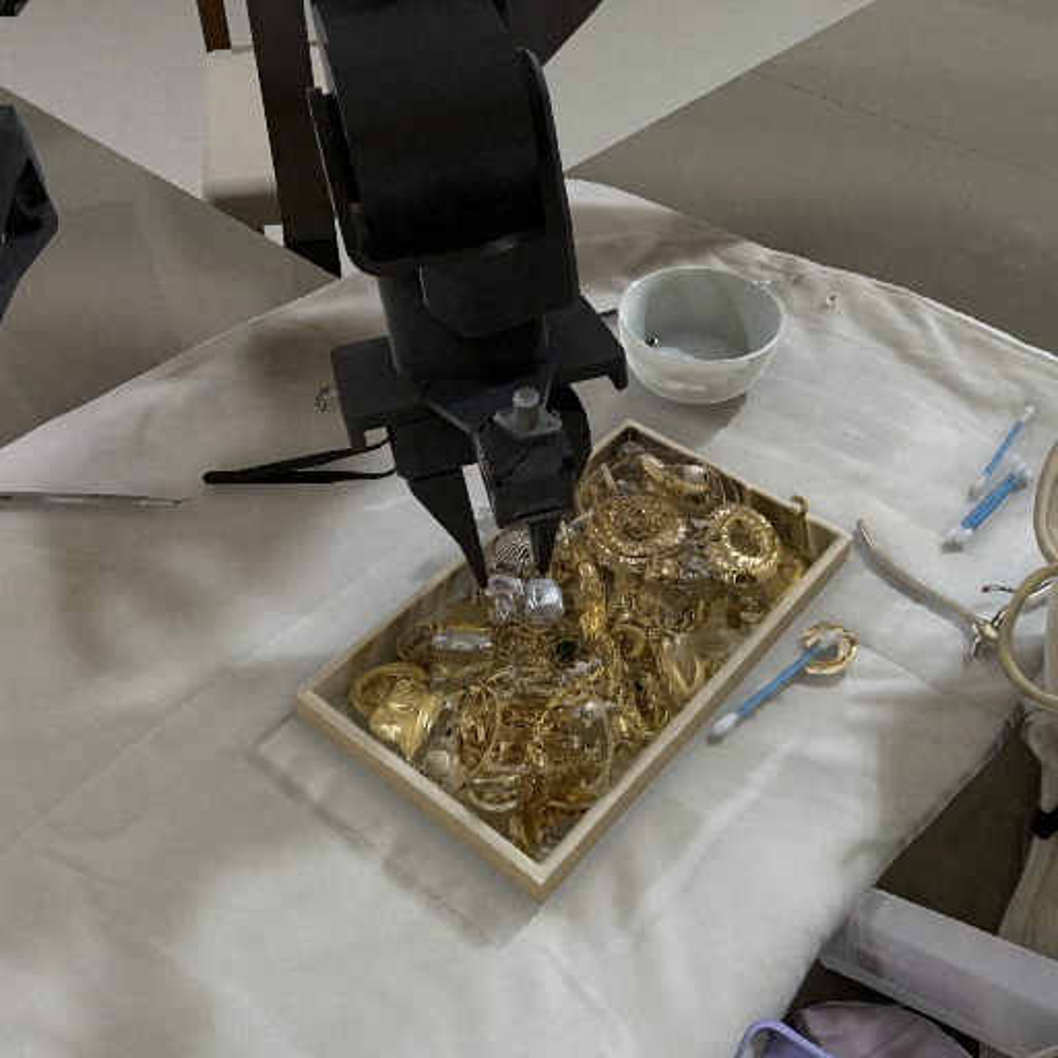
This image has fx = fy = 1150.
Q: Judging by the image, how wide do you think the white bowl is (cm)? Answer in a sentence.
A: The real width of the white bowl is roughly 8.4 cm.
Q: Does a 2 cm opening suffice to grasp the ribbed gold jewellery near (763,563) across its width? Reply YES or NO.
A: NO
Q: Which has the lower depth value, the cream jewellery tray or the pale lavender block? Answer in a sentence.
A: Out of the cream jewellery tray and the pale lavender block, closest to the camera is the pale lavender block.
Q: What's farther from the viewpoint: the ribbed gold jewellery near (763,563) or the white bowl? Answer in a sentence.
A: From the camera's viewpoint, the farther of the ribbed gold jewellery near (763,563) and the white bowl is the white bowl.
